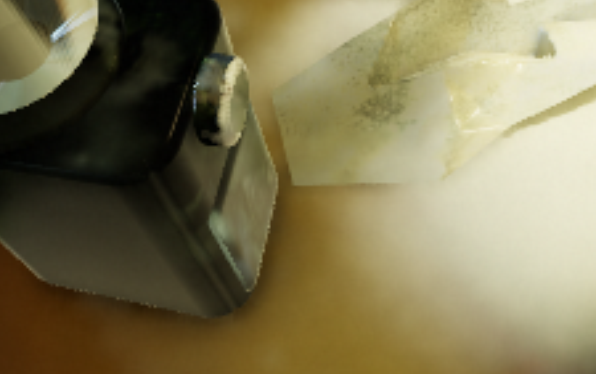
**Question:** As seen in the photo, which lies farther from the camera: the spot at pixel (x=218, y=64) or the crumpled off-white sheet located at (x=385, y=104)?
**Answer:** the crumpled off-white sheet located at (x=385, y=104)

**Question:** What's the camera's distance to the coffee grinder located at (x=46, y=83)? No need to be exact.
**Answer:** 0.33 m

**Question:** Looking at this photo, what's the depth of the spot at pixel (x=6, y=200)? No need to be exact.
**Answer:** 0.38 m

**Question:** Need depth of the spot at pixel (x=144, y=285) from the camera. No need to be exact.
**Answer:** 0.45 m

